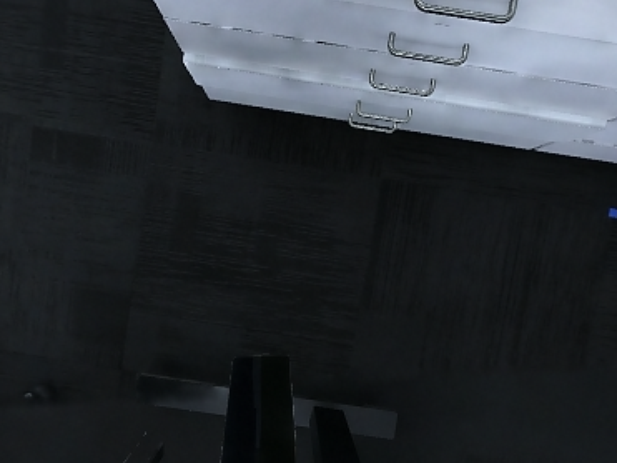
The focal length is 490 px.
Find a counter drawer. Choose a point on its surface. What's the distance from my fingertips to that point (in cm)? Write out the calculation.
Where the fingertips would meet: pixel (262, 394), depth ≈ 9.7 cm
Counter drawer: pixel (355, 89), depth ≈ 86.9 cm
Ahead = object depth - fingertip depth = 86.9 - 9.7 = 77.2 cm
Right of the fingertips ≈ 13.8 cm
Down from the fingertips ≈ -34.9 cm
Distance = sqrt(ahead^2 + right^2 + down^2) = sqrt(77.2^2 + 13.8^2 + (-34.9)^2) = 85.8 cm
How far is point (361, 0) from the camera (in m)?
0.572
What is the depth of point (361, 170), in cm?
126.0
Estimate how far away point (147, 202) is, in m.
1.274
